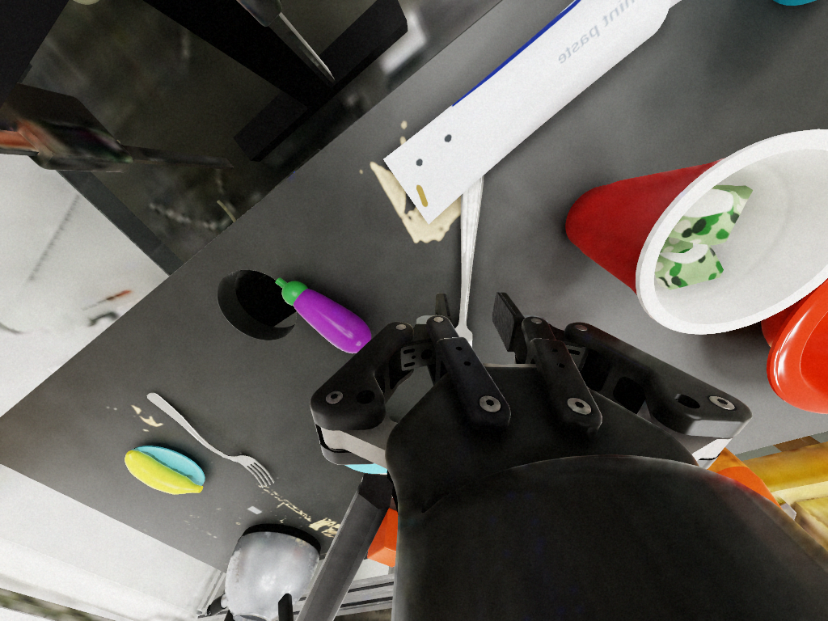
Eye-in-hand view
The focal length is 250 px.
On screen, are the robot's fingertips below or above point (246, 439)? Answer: The robot's fingertips appear above point (246, 439) in the camera image.
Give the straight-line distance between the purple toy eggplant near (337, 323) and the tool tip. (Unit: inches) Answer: Approximately 4.2 inches.
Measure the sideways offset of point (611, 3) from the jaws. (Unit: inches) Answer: Close to 2.1 inches right.
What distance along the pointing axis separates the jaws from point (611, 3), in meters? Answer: 0.017 meters in the pointing direction.
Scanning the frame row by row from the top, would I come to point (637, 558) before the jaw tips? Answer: No.
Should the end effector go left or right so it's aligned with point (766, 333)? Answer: That's right.
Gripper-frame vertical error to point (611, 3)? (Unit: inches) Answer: Move the gripper 5.8 inches up.
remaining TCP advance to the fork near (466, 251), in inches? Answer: Looks like 1.7 inches.
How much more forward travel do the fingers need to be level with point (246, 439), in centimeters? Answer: Estimated 5.1 centimeters.
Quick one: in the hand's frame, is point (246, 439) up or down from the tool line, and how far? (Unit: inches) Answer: You'd move 8.6 inches down.
